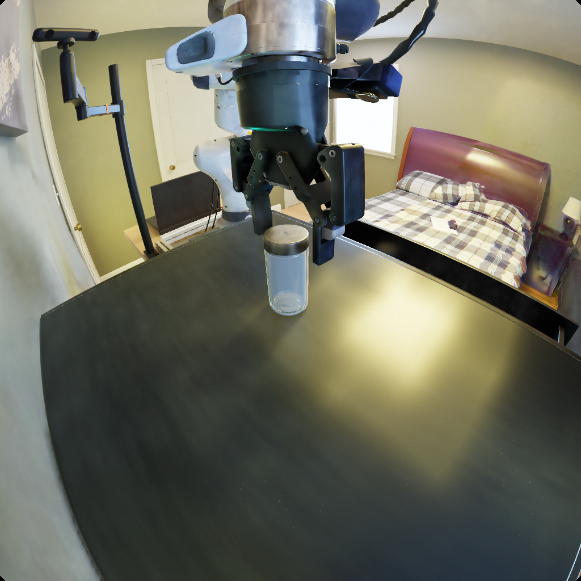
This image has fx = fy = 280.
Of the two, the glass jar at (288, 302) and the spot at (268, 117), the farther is the glass jar at (288, 302).
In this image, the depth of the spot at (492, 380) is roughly 217 millimeters.
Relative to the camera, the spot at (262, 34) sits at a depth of 129 millimeters.
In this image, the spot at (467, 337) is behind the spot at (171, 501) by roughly 116 millimeters.
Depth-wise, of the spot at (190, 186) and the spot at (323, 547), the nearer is the spot at (323, 547).
